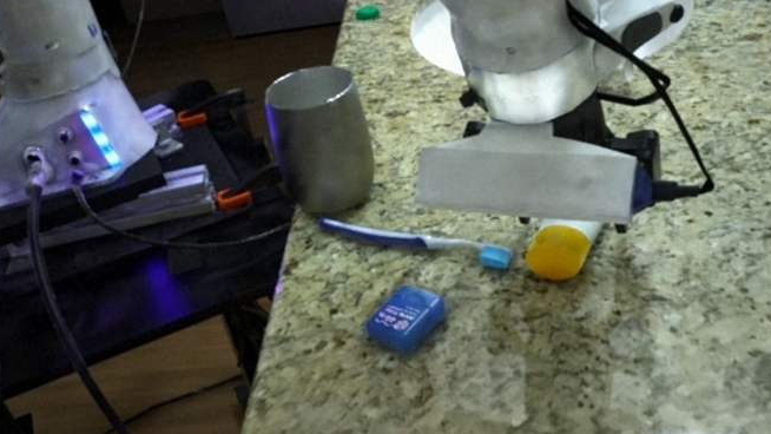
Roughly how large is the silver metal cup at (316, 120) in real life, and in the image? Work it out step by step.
Physical span ≈ 13.0 cm
Edges: (304, 69), (339, 209)
Apparent span = √((339 − 304)² + (209 − 69)²) = 144 px
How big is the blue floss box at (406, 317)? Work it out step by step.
Physical span ≈ 5.2 cm
Edges: (382, 342), (430, 293)
Apparent span = √((430 − 382)² + (342 − 293)²) = 69 px
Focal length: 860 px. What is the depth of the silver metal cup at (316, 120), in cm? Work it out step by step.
Depth = focal length × physical span / apparent span = 860 × 13.0 / 144 = 77.6 cm
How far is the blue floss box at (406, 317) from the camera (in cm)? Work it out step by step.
Depth = focal length × physical span / apparent span = 860 × 5.2 / 69 = 64.8 cm
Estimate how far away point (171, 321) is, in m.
0.884
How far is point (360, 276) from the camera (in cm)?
70.1
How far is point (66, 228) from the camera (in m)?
1.012
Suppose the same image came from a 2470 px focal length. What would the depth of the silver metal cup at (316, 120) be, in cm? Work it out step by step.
Depth = focal length × physical span / apparent span = 2470 × 13.0 / 144 = 223.0 cm
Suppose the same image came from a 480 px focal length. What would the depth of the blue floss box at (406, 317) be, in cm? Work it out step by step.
Depth = focal length × physical span / apparent span = 480 × 5.2 / 69 = 36.2 cm
